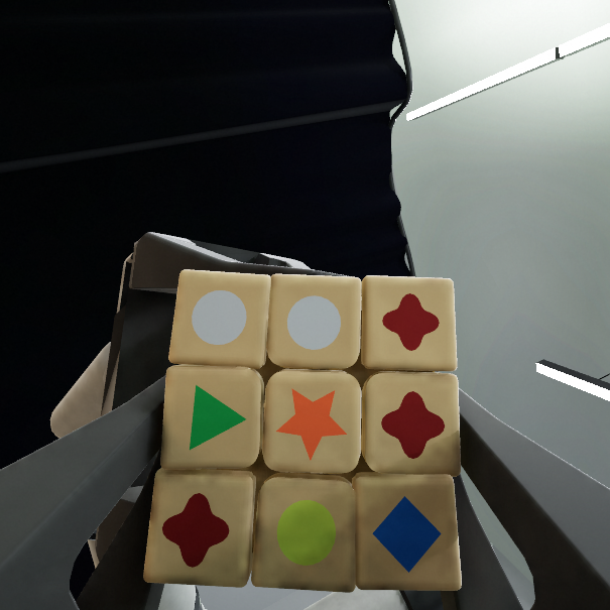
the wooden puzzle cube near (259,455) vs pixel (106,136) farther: Pixel (106,136)
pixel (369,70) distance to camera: 5 feet
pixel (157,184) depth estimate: 5 feet
